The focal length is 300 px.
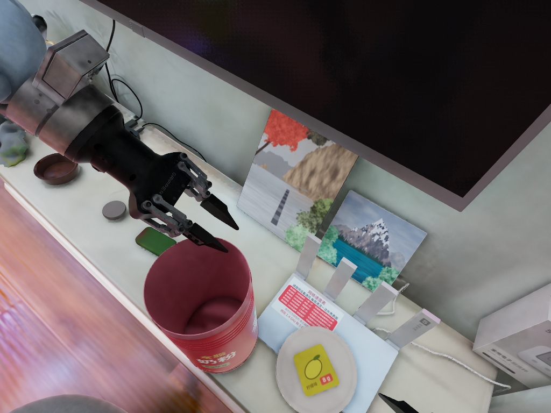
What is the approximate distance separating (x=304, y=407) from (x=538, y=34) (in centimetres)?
52.5

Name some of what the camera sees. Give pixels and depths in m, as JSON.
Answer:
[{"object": "red milk tin", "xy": [184, 285], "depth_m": 0.475}, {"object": "white router", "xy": [301, 310], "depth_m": 0.553}, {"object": "white power cord", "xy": [508, 387], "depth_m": 0.550}, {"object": "yellow packet", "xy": [312, 383], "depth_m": 0.477}, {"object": "reddish-brown dish", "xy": [61, 173], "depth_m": 0.711}]

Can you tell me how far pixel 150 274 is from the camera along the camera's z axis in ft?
1.235

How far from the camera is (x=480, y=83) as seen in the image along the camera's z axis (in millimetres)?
286

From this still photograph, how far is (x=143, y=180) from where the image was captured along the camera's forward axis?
319 millimetres

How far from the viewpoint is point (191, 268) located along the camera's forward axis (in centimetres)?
45.8

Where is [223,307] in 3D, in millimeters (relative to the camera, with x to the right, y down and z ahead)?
(-95, 185, 554)

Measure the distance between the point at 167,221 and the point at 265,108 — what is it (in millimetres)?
382

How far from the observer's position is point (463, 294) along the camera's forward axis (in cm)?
59.9

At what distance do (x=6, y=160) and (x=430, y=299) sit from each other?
3.370 ft

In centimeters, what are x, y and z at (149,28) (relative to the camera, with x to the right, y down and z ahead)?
(-22.7, -32.0, 54.6)

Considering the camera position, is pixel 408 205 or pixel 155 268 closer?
pixel 155 268

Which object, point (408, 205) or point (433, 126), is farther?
point (408, 205)

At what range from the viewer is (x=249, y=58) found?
0.442m

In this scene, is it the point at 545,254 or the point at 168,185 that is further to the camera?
the point at 545,254

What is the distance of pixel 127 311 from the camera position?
96.4cm

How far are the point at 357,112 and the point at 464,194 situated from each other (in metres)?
0.162

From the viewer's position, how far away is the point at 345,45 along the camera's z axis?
1.131ft
